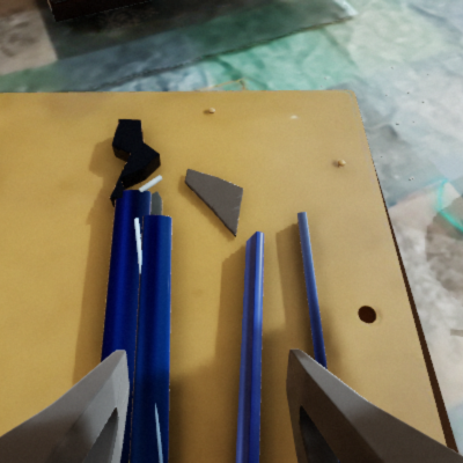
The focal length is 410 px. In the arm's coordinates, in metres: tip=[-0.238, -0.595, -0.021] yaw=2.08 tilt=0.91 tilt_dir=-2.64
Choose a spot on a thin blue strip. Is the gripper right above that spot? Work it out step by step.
Thin blue strip: pixel (249, 421)
Where the gripper would land: (204, 396)
Error right in the picture: about 0.017 m
Error up in the picture: about -0.011 m
Picture right, in the arm's axes = (cos(yaw), sin(yaw)) = (cos(2.08), sin(2.08)) = (-0.487, 0.873)
Picture up, in the arm's axes = (-sin(yaw), cos(yaw)) = (-0.873, -0.487)
Move = error right * picture right + error up * picture up = 0.017 * (-0.487, 0.873) + (-0.011) * (-0.873, -0.487) = (0.001, 0.020) m
Goal = tip + move = (-0.238, -0.595) + (0.001, 0.020) = (-0.237, -0.575) m
Length of the move = sqrt(0.001^2 + 0.020^2) = 0.02002 m
Lined up (within 0.02 m)? 0.02002 >= 0.02, so no
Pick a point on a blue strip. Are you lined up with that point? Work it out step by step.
Blue strip: pixel (149, 373)
Where the gripper would land: (204, 396)
Error right in the picture: about -0.021 m
Error up in the picture: about 0.007 m
Picture right, in the arm's axes = (cos(yaw), sin(yaw)) = (cos(2.08), sin(2.08)) = (-0.487, 0.873)
Picture up, in the arm's axes = (-sin(yaw), cos(yaw)) = (-0.873, -0.487)
Move = error right * picture right + error up * picture up = -0.021 * (-0.487, 0.873) + 0.007 * (-0.873, -0.487) = (0.004, -0.022) m
Goal = tip + move = (-0.238, -0.595) + (0.004, -0.022) = (-0.234, -0.617) m
Length of the move = sqrt(0.004^2 + (-0.022)^2) = 0.022 m
Lined up (within 0.02 m)? 0.022 >= 0.02, so no
